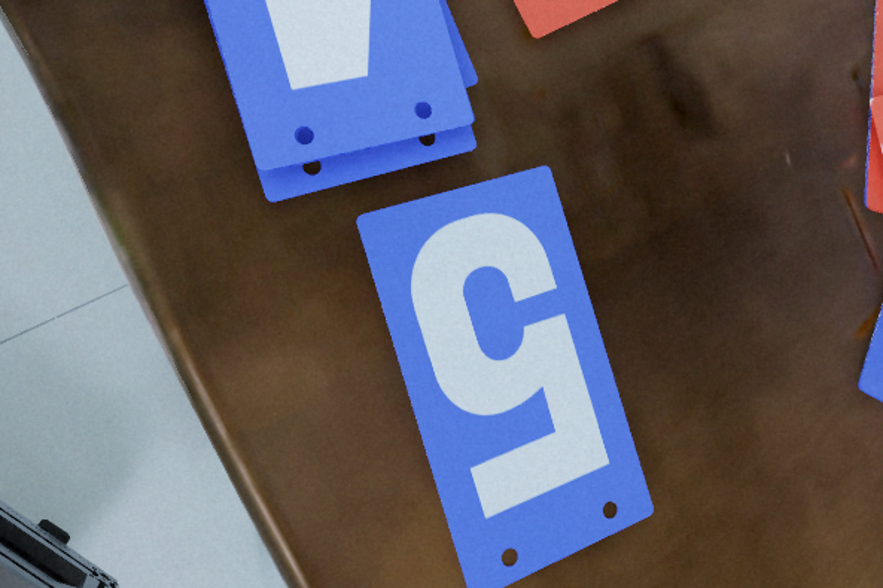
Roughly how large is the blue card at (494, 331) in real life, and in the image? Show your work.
Real size ≈ 14.0 cm
Opposite edges: (452, 190), (563, 558)
Size in the image = sqrt((563 - 452)^2 + (558 - 190)^2) = 384 px
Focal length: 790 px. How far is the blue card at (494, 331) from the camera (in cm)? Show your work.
Depth = focal length * real size / size in the image = 790 * 14.0 / 384 = 28.8 cm
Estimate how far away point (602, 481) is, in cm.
29.6
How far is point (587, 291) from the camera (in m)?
0.303
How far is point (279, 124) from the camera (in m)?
0.259
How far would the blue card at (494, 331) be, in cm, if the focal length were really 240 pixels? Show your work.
Depth = focal length * real size / size in the image = 240 * 14.0 / 384 = 8.8 cm
